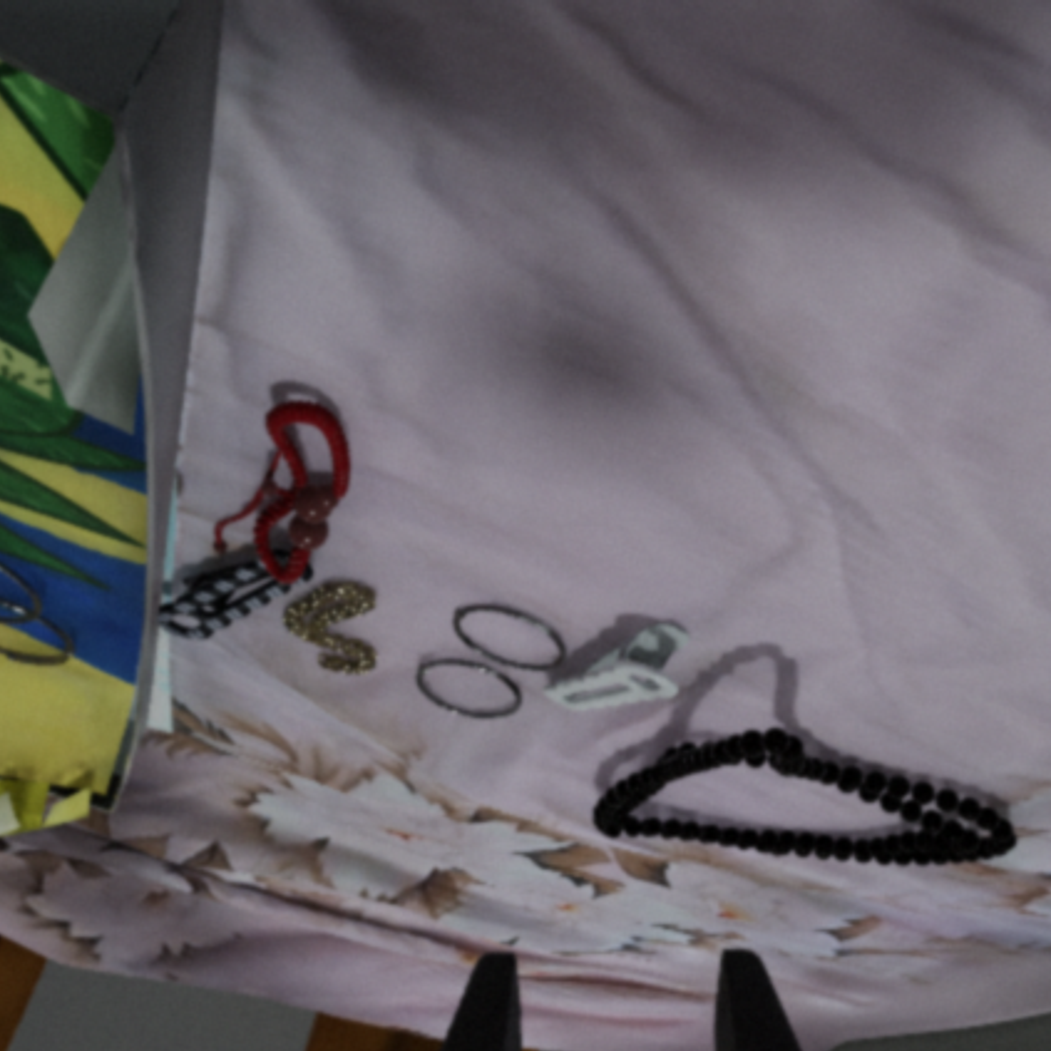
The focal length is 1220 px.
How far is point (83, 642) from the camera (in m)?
0.373
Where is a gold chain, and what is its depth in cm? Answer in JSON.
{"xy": [363, 664], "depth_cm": 34.8}
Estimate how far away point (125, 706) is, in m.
0.407
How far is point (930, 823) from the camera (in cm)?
32.6
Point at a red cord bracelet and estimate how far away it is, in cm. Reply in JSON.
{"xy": [311, 532], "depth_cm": 27.1}
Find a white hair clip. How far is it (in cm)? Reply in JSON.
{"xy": [659, 639], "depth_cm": 29.3}
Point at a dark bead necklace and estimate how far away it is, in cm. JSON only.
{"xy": [957, 841], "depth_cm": 32.8}
